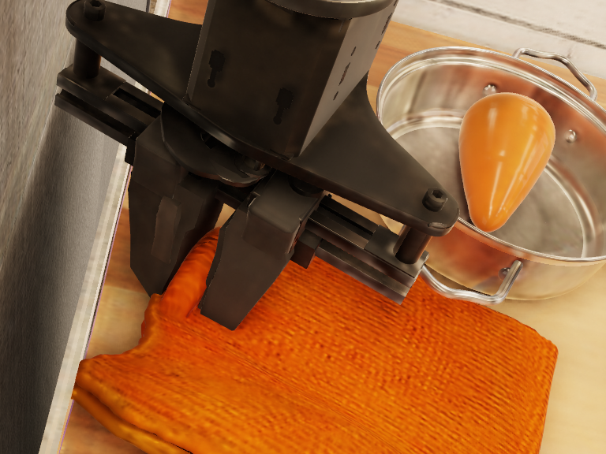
From the camera's viewpoint, the closer of pixel <264, 94> and the carrot seen at <495, 148> is pixel <264, 94>.
Going straight from pixel <317, 418> to pixel <383, 100> covers 12.0 cm.
Pixel <393, 244> and the carrot seen at <495, 148> are 10.1 cm apart.
